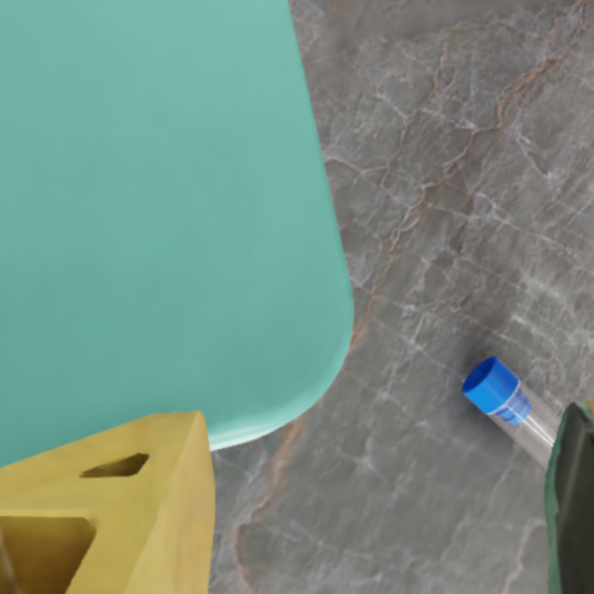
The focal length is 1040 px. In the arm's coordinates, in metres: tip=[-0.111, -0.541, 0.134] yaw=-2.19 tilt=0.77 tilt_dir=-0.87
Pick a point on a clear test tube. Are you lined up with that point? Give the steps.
Clear test tube: pixel (521, 425)
Going straight down, the gripper lands at: (280, 417)
Offset right in the picture ≈ 0.100 m
Offset up in the picture ≈ -0.010 m
Picture right, in the arm's axes = (cos(yaw), sin(yaw)) = (cos(-2.19), sin(-2.19)) = (-0.580, -0.814)
Picture up, in the arm's axes = (-sin(yaw), cos(yaw)) = (0.814, -0.580)
Move = offset right * picture right + offset up * picture up = 0.100 * (-0.580, -0.814) + (-0.010) * (0.814, -0.580) = (-0.066, -0.076) m
Goal = tip + move = (-0.111, -0.541) + (-0.066, -0.076) = (-0.177, -0.617) m
Distance to move = sqrt((-0.066)^2 + (-0.076)^2) = 0.101 m
Lined up (within 0.02 m)? 0.101 >= 0.02, so no
